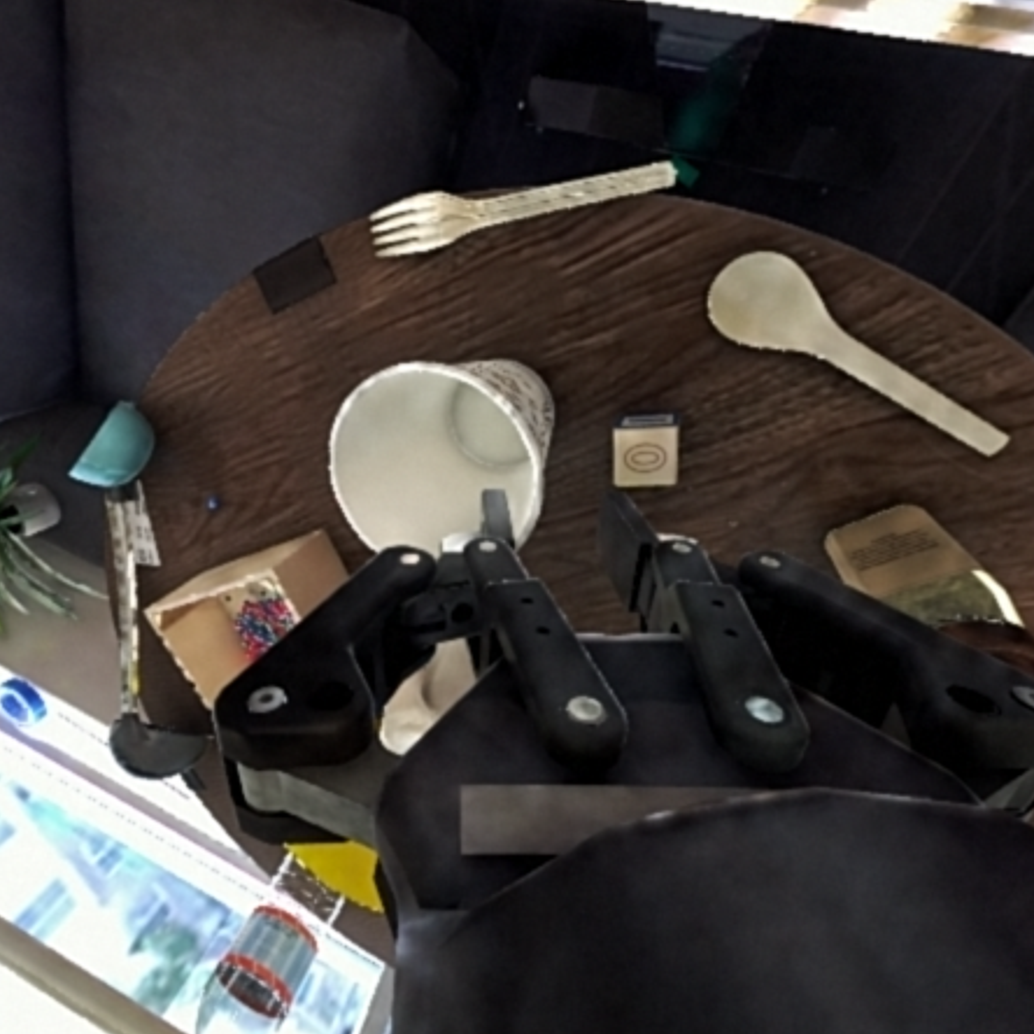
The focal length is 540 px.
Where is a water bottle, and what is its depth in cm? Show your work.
Position in the image: (280, 930)
Opposite edges: (228, 947), (297, 991)
Apparent size = sqrt((297 - 228)^2 + (991 - 947)^2) = 82 px
True size: about 6.1 cm
Distance from the camera = focal length * true size / apparent size = 540 * 6.1 / 82 = 40.2 cm
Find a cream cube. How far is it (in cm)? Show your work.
Position in the image: (650, 450)
Opposite edges: (647, 415), (647, 486)
Apparent size = 486 - 415 = 71 px
True size: about 3.6 cm
Distance from the camera = focal length * true size / apparent size = 540 * 3.6 / 71 = 27.4 cm
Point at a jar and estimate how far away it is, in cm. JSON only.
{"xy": [904, 560], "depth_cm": 22.6}
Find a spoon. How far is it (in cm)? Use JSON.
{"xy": [790, 320], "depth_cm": 24.2}
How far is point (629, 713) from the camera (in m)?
0.083
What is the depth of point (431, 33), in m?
1.090
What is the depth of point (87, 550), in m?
1.206
